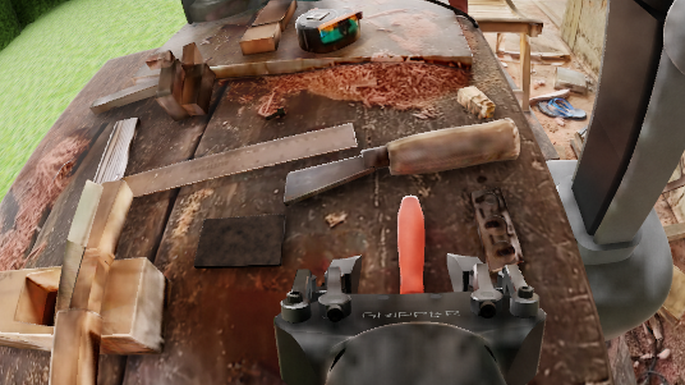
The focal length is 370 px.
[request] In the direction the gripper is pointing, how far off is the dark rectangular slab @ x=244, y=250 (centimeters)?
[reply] ~5.8 centimetres
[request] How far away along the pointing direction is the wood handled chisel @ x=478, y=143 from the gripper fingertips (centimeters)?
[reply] ~10.3 centimetres
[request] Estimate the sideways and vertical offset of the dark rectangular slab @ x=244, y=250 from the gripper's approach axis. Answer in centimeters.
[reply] left by 13.4 centimetres, down by 1.6 centimetres
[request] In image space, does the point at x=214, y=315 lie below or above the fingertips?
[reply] below
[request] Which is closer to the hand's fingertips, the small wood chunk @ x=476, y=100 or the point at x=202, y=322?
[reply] the point at x=202, y=322
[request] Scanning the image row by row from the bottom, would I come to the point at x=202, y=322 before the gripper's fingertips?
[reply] yes
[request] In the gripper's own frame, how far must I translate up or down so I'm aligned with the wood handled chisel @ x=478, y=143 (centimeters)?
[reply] up by 7.5 centimetres
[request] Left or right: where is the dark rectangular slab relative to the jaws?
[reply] left
